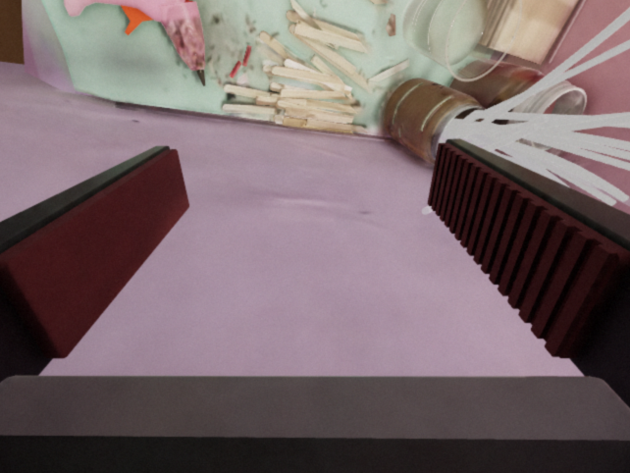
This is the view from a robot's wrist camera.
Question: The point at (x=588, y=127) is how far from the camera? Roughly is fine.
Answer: Close to 0.31 m.

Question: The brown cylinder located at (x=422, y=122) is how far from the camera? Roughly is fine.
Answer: Close to 0.42 m.

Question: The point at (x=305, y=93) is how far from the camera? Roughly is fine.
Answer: Close to 0.43 m.

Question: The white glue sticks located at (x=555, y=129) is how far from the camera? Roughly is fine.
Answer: Close to 0.33 m.

